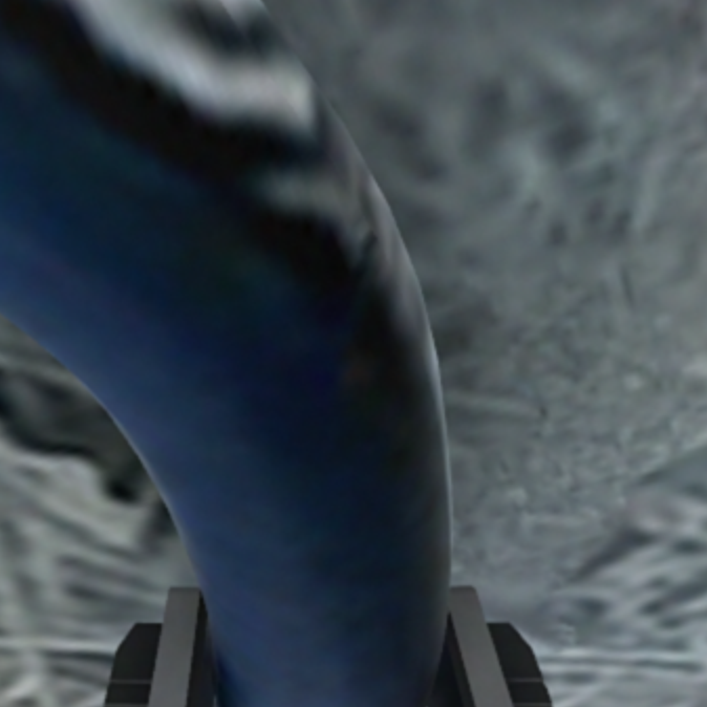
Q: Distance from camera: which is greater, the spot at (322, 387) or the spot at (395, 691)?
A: The spot at (395, 691)
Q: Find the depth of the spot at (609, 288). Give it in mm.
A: 117 millimetres
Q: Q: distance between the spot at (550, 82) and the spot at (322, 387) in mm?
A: 50 millimetres
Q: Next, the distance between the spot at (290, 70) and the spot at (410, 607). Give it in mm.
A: 65 millimetres
